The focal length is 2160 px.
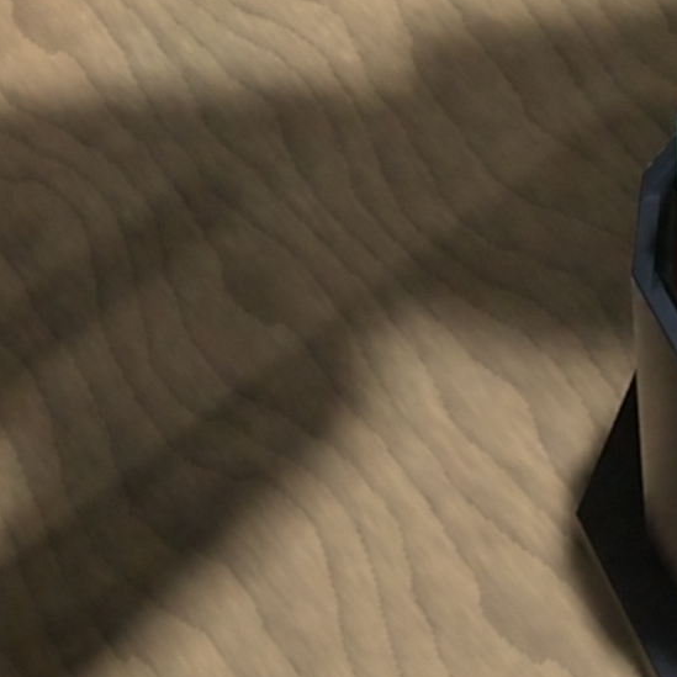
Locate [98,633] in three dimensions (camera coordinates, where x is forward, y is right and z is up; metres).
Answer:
(0.285, -0.032, -0.039)

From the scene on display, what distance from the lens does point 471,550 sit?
283mm

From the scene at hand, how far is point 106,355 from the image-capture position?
0.31 metres

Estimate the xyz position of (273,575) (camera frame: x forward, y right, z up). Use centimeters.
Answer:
(28.6, -0.9, -3.1)

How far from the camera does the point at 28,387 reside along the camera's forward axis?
306mm

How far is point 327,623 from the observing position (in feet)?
0.92

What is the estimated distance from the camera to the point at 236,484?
29.3 cm

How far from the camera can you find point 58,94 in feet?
1.09

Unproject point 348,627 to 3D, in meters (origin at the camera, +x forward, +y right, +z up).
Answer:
(0.280, 0.001, -0.037)

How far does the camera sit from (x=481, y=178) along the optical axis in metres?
0.31

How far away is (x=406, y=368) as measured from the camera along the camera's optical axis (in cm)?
29.9

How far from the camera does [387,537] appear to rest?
0.938ft
